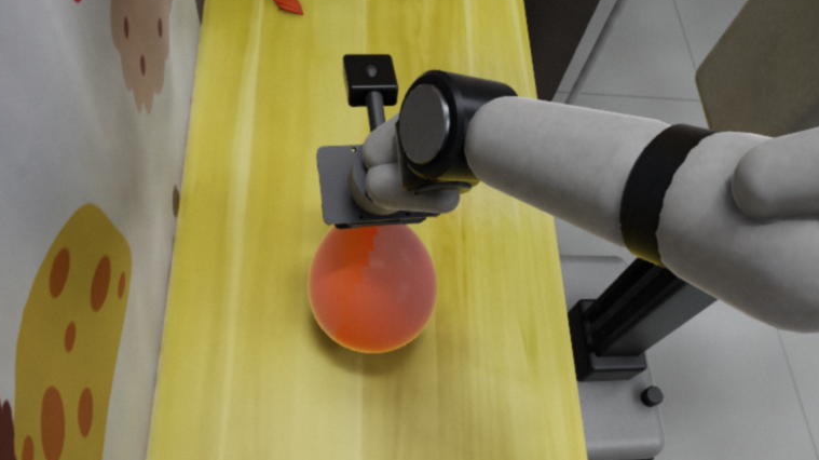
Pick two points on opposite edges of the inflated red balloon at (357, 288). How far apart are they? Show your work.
True span: about 12.8 cm
Opposite edges: (307, 289), (438, 287)
Span in pixels = sqrt((438 - 307)^2 + (289 - 287)^2) = 131 px
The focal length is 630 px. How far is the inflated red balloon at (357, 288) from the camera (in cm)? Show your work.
Distance from the camera = focal length * true span / span in pixels = 630 * 12.8 / 131 = 61.6 cm
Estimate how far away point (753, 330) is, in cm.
171.7
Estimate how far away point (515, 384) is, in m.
0.72
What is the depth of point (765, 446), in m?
1.58
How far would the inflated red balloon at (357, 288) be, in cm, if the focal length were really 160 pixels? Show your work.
Distance from the camera = focal length * true span / span in pixels = 160 * 12.8 / 131 = 15.6 cm
